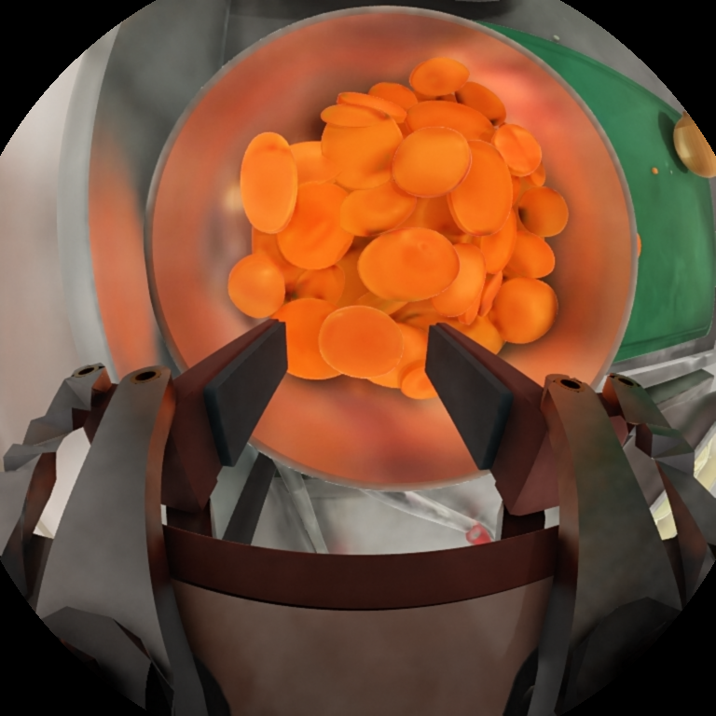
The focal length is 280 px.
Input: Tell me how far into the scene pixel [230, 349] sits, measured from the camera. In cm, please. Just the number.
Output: 6.8
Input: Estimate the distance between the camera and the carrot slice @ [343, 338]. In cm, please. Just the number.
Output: 12.6
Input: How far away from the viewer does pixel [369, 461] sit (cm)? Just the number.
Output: 13.4
